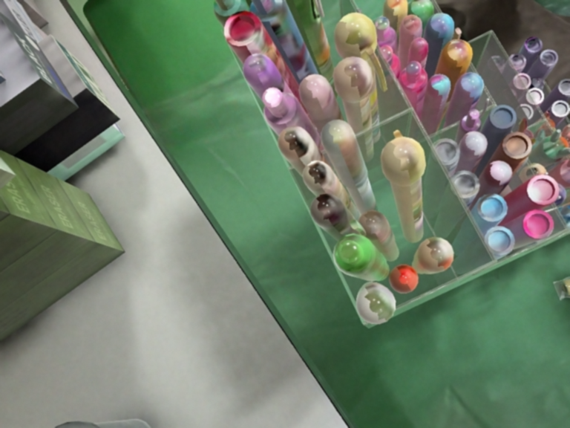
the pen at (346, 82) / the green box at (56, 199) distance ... 216 millimetres
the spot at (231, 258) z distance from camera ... 377 millimetres
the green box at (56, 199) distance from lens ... 332 millimetres
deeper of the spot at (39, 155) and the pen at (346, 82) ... The spot at (39, 155)
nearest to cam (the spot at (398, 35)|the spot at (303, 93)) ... The spot at (303, 93)
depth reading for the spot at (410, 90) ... 263 millimetres
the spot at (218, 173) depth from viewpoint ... 560 millimetres
